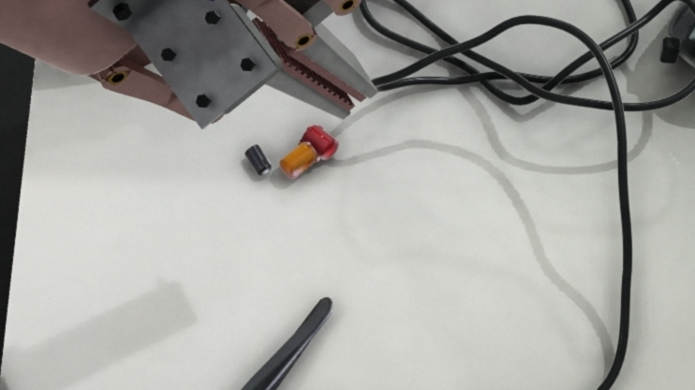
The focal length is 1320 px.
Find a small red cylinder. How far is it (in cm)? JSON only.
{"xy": [318, 141], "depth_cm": 58.0}
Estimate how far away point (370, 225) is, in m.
0.568
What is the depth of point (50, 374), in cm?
53.3
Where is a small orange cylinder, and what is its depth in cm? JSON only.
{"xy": [295, 157], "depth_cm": 57.5}
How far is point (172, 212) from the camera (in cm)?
57.3
